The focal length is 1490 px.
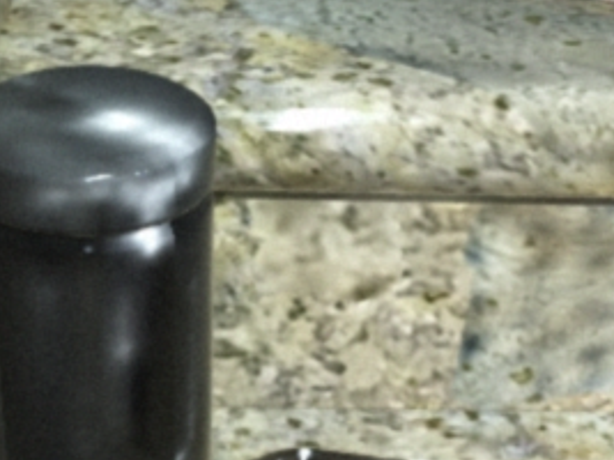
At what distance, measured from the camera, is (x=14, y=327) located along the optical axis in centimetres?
38.6

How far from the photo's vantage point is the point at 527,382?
19.38 inches

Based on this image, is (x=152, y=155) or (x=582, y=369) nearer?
(x=152, y=155)

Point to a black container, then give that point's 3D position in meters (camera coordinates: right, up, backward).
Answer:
(88,382), at (-0.057, -0.040, -0.389)

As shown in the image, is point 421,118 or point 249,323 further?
point 249,323

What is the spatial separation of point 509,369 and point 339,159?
0.335ft

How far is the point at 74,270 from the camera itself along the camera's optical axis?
1.221ft

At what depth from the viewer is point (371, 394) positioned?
19.39 inches

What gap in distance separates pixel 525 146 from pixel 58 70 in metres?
0.136

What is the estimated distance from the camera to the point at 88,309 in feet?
1.241

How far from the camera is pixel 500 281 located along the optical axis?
18.60 inches

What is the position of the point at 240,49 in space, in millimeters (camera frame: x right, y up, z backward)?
(-20, 55, -460)

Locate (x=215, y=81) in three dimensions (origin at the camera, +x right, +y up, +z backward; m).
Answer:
(-0.027, 0.043, -0.439)

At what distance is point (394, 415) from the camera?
0.494 m

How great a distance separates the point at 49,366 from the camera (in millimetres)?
388

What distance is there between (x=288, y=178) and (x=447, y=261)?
6.2 centimetres

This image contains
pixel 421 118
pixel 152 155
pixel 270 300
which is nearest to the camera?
pixel 152 155

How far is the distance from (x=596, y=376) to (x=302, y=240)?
0.365 ft
